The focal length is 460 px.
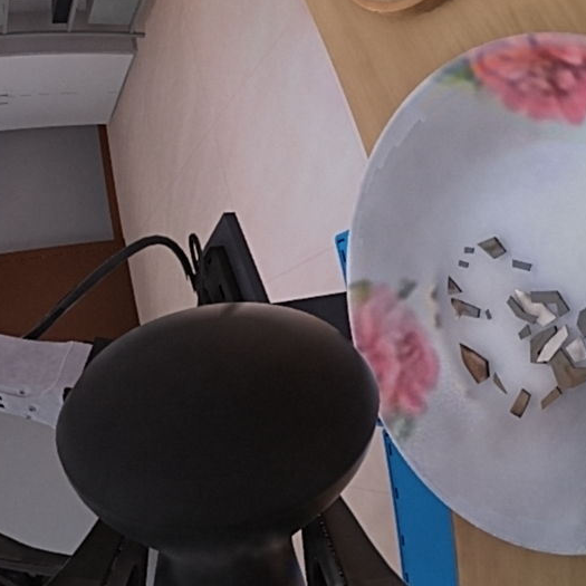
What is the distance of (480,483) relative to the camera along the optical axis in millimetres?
188

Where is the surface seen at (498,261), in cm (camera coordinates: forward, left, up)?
(19.6, -9.4, 1.5)

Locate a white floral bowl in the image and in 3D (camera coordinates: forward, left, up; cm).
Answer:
(536, 342), at (18.1, -10.7, -1.9)

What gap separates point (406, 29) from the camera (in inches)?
8.83

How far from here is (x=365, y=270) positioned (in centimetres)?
23.2

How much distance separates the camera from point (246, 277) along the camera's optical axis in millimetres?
389

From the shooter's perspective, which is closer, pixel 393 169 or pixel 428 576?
pixel 393 169

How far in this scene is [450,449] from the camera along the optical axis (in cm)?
20.5

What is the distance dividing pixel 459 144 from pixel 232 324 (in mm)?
158

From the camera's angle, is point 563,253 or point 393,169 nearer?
point 563,253

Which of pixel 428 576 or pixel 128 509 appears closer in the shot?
pixel 128 509

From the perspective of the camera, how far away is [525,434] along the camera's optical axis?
184mm

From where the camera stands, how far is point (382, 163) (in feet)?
0.683

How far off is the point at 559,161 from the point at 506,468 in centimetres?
13.4

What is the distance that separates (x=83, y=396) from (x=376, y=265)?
0.615ft

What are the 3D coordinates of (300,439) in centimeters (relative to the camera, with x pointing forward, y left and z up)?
(5.2, -0.1, -1.7)

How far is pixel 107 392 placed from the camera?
60mm

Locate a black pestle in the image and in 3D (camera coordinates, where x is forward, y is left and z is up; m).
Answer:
[238,443], at (0.050, 0.006, -0.017)

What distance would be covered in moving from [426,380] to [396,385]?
1.6 cm
